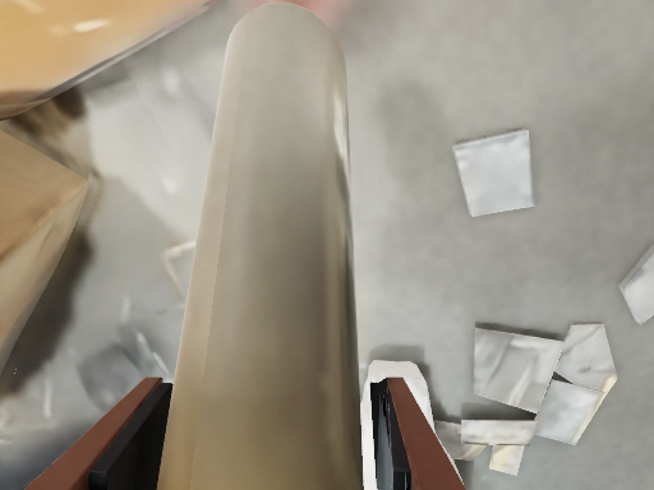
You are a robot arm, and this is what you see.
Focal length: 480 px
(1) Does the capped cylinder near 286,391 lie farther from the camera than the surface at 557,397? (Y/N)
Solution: N
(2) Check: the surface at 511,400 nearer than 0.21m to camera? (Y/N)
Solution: N
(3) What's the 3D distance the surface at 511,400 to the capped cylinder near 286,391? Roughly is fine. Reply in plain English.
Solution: Around 0.39m, point to point.
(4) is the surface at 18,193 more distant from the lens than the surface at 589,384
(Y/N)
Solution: N
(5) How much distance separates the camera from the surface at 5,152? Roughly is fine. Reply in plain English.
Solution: The surface at 5,152 sits about 0.32m away.
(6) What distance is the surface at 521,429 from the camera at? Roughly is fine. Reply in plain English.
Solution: It's roughly 0.43m from the lens.
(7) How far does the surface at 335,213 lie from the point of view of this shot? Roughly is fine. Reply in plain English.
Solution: About 0.12m.
